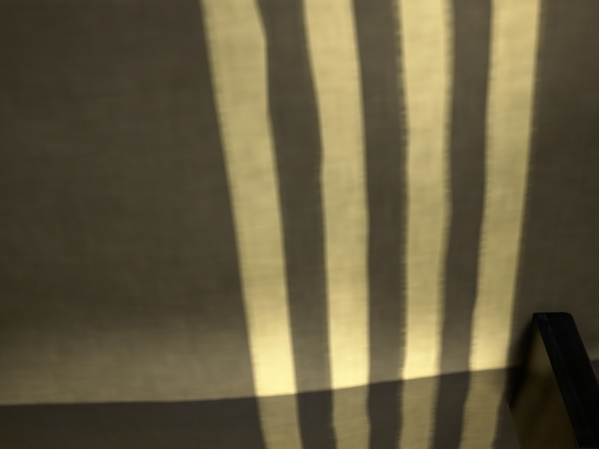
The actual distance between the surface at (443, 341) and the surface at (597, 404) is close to 25mm.
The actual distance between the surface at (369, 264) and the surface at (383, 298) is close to 7mm.
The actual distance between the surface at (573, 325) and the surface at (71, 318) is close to 72mm.
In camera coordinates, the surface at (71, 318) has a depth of 121mm.
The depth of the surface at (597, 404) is 118mm.
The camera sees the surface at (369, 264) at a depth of 122mm.
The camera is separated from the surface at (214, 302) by 121mm.
